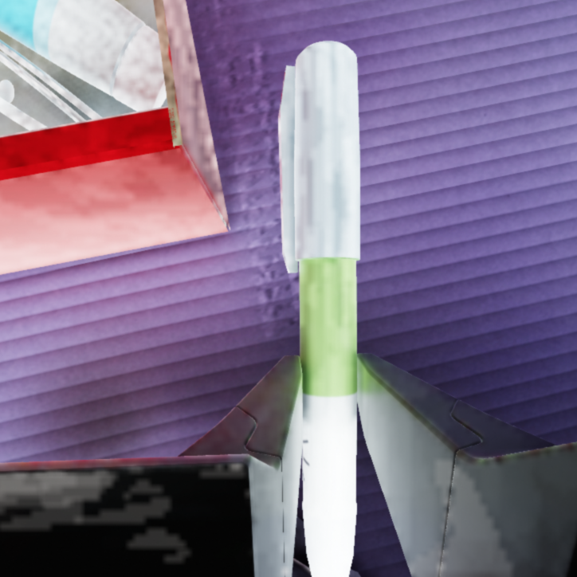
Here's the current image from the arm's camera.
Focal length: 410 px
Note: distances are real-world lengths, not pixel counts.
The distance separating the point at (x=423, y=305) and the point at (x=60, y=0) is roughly 0.191 m.
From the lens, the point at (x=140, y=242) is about 0.181 m away.
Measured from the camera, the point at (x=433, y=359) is 0.194 m away.
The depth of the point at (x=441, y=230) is 0.195 m.
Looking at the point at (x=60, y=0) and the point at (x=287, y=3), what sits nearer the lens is the point at (x=60, y=0).
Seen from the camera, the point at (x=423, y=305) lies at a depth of 0.195 m.
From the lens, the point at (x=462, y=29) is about 0.198 m away.
